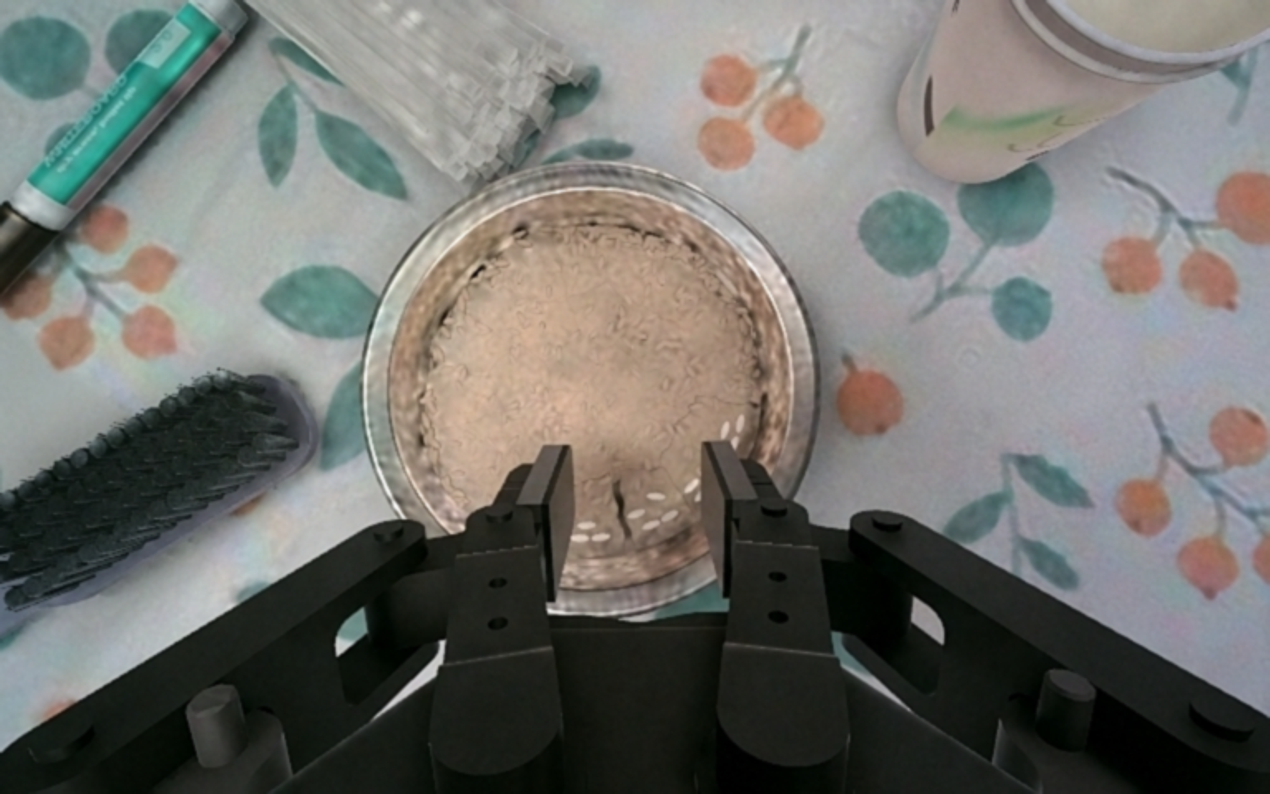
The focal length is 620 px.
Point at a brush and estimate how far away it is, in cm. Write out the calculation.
Location: (209, 475)
Opposite edges: (101, 433), (170, 548)
Apparent span = sqrt((170 - 101)**2 + (548 - 433)**2) = 134 px
True span ~ 4.3 cm
Depth = focal length * true span / apparent span = 620 * 4.3 / 134 = 19.9 cm
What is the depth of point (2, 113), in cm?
22.7
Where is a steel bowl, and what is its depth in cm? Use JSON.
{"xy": [463, 239], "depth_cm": 18.5}
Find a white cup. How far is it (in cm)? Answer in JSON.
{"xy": [988, 110], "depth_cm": 17.9}
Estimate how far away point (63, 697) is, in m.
0.212
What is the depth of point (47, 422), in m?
0.219
